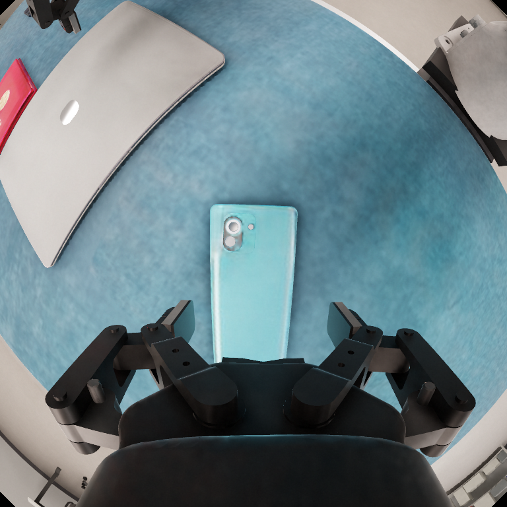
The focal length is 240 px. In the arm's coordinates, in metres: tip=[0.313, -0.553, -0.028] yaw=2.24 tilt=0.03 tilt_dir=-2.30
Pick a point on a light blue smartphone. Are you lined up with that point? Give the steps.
Light blue smartphone: at (265, 287)
Where the gripper would land: (261, 286)
Error right in the image ≈ 0.003 m
Error up in the image ≈ -0.001 m
Image right, in the arm's axes = (cos(yaw), sin(yaw)) = (cos(2.24), sin(2.24)) = (-0.620, 0.784)
Image up, in the arm's axes = (-sin(yaw), cos(yaw)) = (-0.784, -0.620)
Move = error right × image right + error up × image up = 0.003 × (-0.620, 0.784) + (-0.001) × (-0.784, -0.620) = (-0.001, 0.003) m
Target = tip + move = (0.313, -0.553) + (-0.001, 0.003) = (0.312, -0.550) m
Length of the move = √((-0.001)² + 0.003²) = 0.003 m
Lined up (within 0.02 m)? 0.003 < 0.02, so yes
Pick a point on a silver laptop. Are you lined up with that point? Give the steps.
Silver laptop: at (40, 187)
Where the gripper would land: (261, 286)
Error right in the image ≈ -0.256 m
Error up in the image ≈ 0.105 m
Image right, in the arm's axes = (cos(yaw), sin(yaw)) = (cos(2.24), sin(2.24)) = (-0.620, 0.784)
Image up, in the arm's axes = (-sin(yaw), cos(yaw)) = (-0.784, -0.620)
Move = error right × image right + error up × image up = -0.256 × (-0.620, 0.784) + 0.105 × (-0.784, -0.620) = (0.076, -0.266) m
Target = tip + move = (0.313, -0.553) + (0.076, -0.266) = (0.389, -0.819) m
Length of the move = √(0.076² + (-0.266)²) = 0.277 m
Lined up (within 0.02 m)? 0.277 ≥ 0.02, so no
